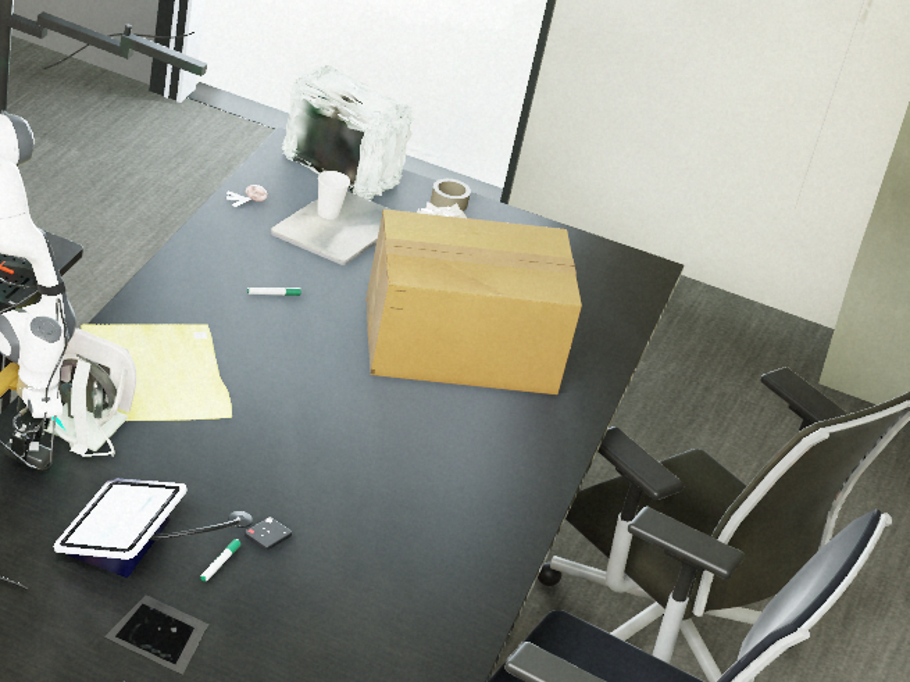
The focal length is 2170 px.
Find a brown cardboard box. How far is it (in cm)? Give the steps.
Location: (468, 334)
Opposite edges: (366, 290), (579, 314)
Span in the image = √((579 − 366)² + (314 − 290)²) = 214 px
Real span ≈ 53.7 cm
Distance = focal length × real span / span in the image = 2170 × 53.7 / 214 = 544.5 cm
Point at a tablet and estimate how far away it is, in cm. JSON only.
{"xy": [96, 529], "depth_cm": 451.3}
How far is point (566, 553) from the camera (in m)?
5.899
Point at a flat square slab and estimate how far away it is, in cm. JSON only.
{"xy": [359, 222], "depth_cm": 563.7}
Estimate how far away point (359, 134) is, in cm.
566.4
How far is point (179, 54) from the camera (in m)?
5.103
